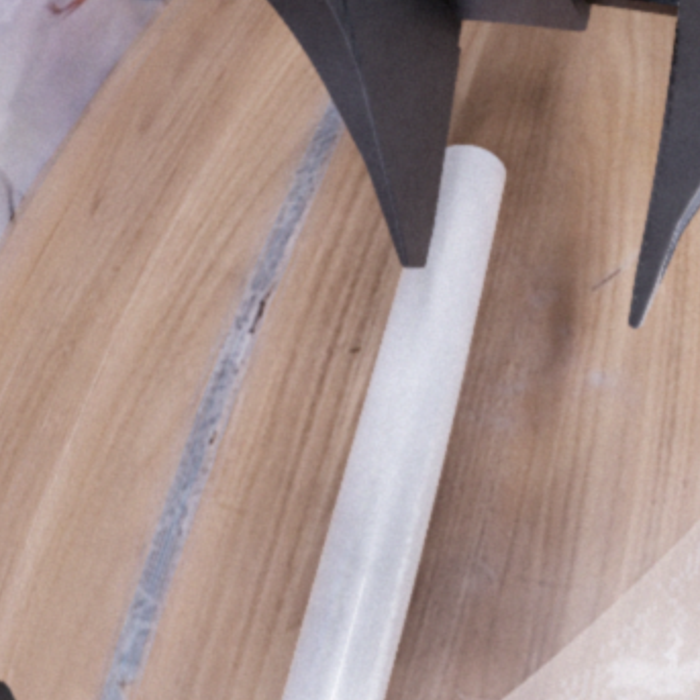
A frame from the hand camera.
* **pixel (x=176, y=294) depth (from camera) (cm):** 39.9
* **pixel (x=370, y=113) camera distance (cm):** 15.1
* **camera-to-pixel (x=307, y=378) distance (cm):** 34.6
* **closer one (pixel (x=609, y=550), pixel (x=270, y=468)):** pixel (x=609, y=550)
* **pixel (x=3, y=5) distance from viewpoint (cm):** 41.8
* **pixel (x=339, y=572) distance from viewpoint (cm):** 25.4
